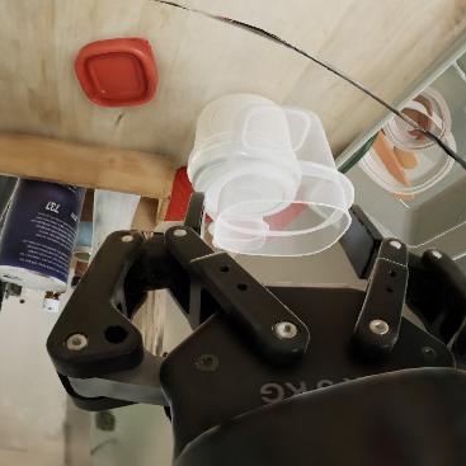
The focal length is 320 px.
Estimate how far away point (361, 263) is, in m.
0.14
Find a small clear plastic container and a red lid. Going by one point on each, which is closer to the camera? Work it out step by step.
Small clear plastic container: pixel (271, 210), depth ~ 18.7 cm
Red lid: pixel (112, 70), depth ~ 23.2 cm
Compare the depths: 18.7 < 23.2
Closer to the camera: small clear plastic container
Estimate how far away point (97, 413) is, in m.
1.39
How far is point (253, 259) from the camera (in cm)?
202.9
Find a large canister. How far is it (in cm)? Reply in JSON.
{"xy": [27, 226], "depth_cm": 27.8}
